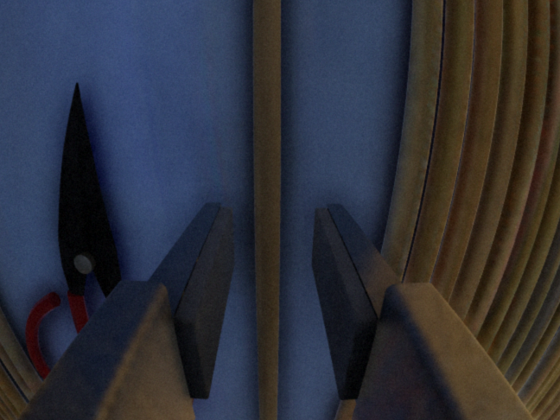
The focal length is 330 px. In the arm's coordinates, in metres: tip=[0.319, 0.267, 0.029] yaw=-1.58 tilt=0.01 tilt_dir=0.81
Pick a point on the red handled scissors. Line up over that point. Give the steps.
Red handled scissors: at (83, 200)
Going straight down, the gripper lands at: (273, 220)
Offset right in the image ~ -0.065 m
Offset up in the image ~ 0.006 m
Image right, in the arm's axes = (cos(yaw), sin(yaw)) = (cos(-1.58), sin(-1.58)) = (-0.009, -1.000)
Image up, in the arm's axes = (-sin(yaw), cos(yaw)) = (1.000, -0.009)
Move = offset right * image right + offset up * image up = -0.065 * (-0.009, -1.000) + 0.006 * (1.000, -0.009) = (0.007, 0.065) m
Target = tip + move = (0.319, 0.267) + (0.007, 0.065) = (0.326, 0.332) m
Distance to move = sqrt(0.007**2 + 0.065**2) = 0.065 m
Lined up already (within 0.02 m)? 0.065 >= 0.02, so no
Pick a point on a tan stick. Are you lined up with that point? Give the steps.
Tan stick: at (412, 117)
Going straight down, the gripper lands at: (273, 220)
Offset right in the image ~ 0.041 m
Offset up in the image ~ 0.033 m
Image right, in the arm's axes = (cos(yaw), sin(yaw)) = (cos(-1.58), sin(-1.58)) = (-0.009, -1.000)
Image up, in the arm's axes = (-sin(yaw), cos(yaw)) = (1.000, -0.009)
Move = offset right * image right + offset up * image up = 0.041 * (-0.009, -1.000) + 0.033 * (1.000, -0.009) = (0.033, -0.041) m
Target = tip + move = (0.319, 0.267) + (0.033, -0.041) = (0.352, 0.226) m
Distance to move = sqrt(0.033**2 + (-0.041)**2) = 0.053 m
Lined up (within 0.02 m)? 0.053 >= 0.02, so no
